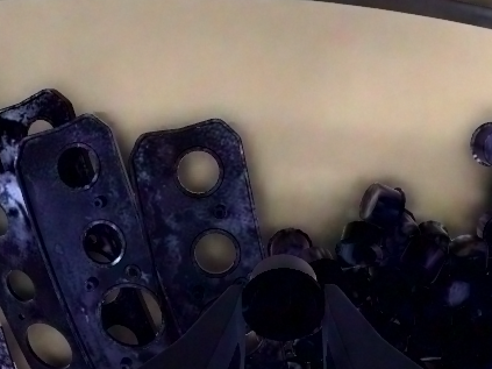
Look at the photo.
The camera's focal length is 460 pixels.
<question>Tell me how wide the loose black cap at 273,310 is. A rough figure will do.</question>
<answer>0.02 m</answer>
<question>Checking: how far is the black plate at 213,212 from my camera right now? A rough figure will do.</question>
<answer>0.20 m</answer>
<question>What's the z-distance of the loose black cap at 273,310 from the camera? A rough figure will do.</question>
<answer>0.12 m</answer>
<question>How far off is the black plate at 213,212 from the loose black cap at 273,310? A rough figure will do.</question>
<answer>0.09 m</answer>
